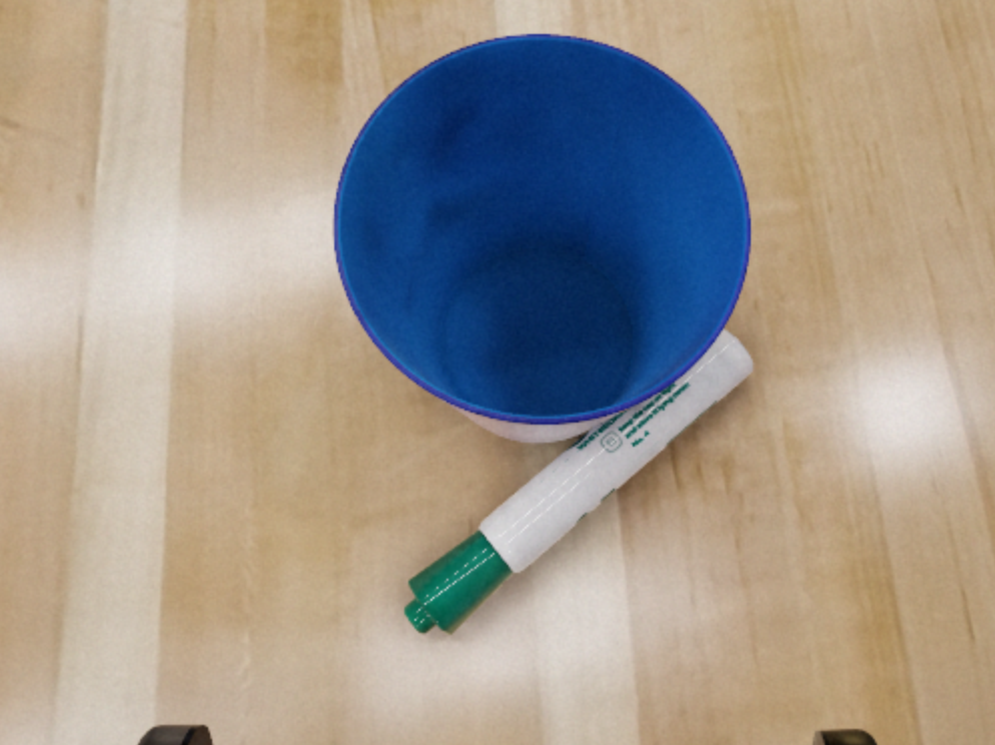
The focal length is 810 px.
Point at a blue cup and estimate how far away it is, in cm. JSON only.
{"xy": [601, 231], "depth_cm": 23.2}
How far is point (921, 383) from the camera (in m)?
0.25
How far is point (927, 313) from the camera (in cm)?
25.8
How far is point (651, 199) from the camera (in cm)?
20.1
